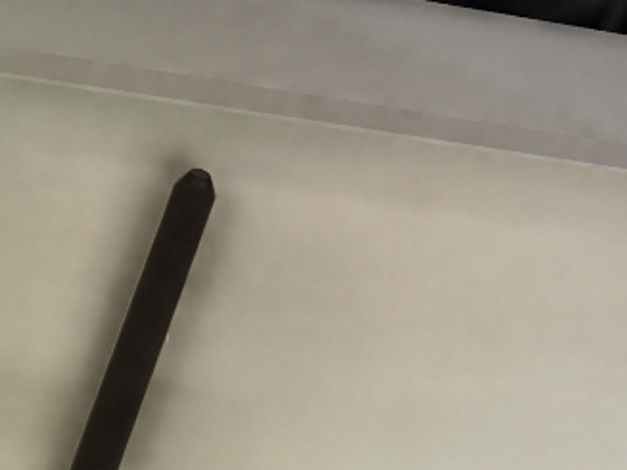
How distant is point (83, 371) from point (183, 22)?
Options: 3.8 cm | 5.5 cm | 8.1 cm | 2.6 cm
5.5 cm
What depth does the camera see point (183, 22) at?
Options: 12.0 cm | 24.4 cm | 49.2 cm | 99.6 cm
12.0 cm
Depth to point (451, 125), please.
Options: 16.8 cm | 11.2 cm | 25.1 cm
11.2 cm
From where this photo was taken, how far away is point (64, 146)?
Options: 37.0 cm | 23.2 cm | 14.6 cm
14.6 cm
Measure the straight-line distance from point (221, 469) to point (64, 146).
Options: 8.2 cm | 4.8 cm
4.8 cm
